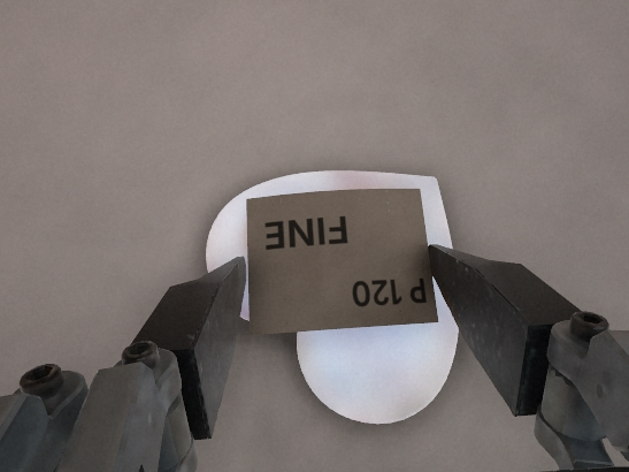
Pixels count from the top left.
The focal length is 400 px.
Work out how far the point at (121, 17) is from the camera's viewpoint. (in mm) 168
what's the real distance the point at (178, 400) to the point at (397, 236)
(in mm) 84
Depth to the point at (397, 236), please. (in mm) 128
